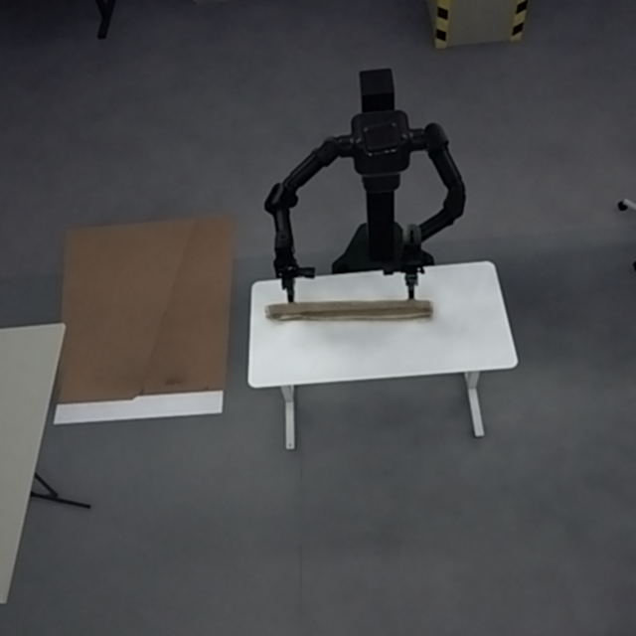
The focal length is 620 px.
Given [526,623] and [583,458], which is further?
[583,458]

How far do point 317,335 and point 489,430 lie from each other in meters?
1.19

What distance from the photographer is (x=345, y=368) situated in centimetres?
279.8

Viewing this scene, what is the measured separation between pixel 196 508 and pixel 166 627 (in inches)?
22.76

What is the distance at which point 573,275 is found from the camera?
389.9 cm

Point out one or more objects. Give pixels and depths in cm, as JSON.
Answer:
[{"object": "long brown towel", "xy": [380, 314], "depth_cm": 292.6}]

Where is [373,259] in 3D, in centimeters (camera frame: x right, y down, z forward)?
(32.7, -34.5, 369.5)

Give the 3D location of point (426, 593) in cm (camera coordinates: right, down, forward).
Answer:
(52.1, 132.2, 298.5)

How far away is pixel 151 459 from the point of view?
349.4cm

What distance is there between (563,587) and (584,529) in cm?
31.0

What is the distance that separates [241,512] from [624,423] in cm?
210.0

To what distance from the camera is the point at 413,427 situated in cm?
345.0

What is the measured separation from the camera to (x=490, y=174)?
443.6 cm

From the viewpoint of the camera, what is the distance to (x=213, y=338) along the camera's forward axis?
3.89 m

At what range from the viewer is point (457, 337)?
282.7 centimetres

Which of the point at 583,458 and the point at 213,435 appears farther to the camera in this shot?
the point at 213,435

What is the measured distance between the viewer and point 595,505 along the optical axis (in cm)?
313.4

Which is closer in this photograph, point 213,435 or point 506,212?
point 213,435
